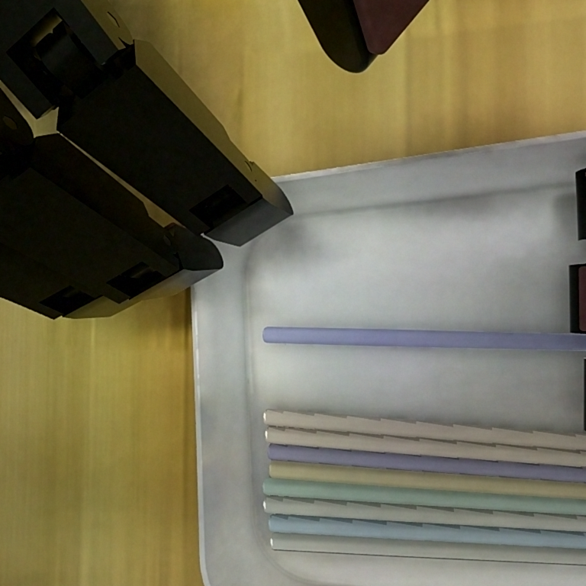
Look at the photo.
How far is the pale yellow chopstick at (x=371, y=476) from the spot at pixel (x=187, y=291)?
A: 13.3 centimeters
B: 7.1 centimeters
A
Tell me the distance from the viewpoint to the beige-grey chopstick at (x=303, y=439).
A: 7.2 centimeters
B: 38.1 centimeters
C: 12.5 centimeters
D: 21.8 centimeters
D
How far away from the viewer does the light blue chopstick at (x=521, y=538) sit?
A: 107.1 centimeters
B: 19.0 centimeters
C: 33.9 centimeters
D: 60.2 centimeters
B
